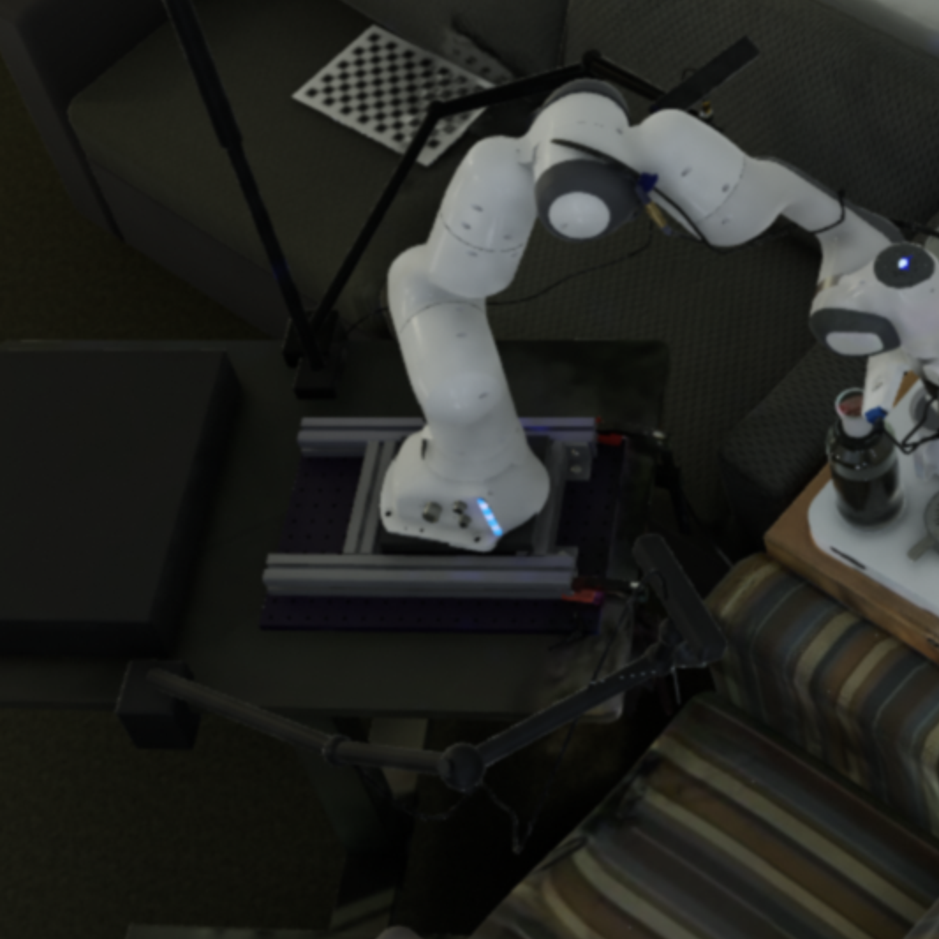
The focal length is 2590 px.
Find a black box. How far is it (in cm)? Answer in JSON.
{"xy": [41, 534], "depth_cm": 342.0}
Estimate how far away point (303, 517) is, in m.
3.48
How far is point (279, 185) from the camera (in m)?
4.32
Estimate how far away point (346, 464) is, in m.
3.53
